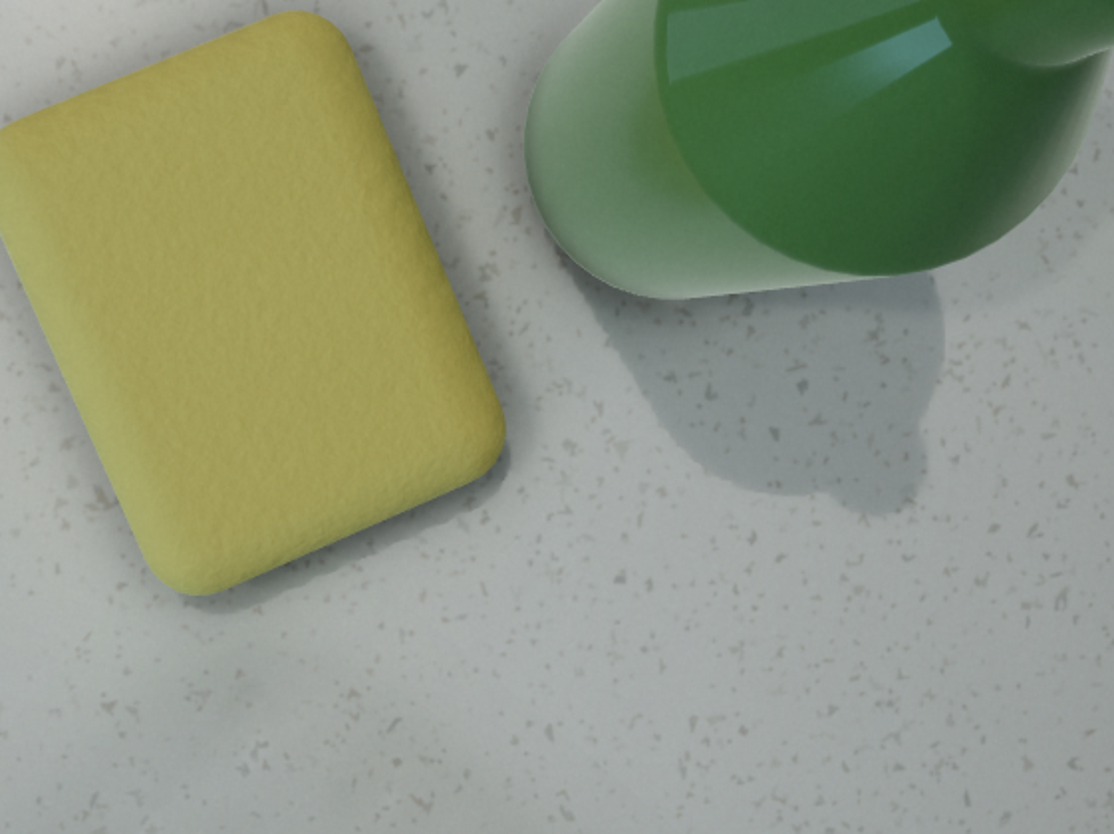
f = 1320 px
1. Give me the depth of the yellow sponge at (273, 320).
27.5cm
2. how wide the yellow sponge at (273, 320) is?
8.2cm
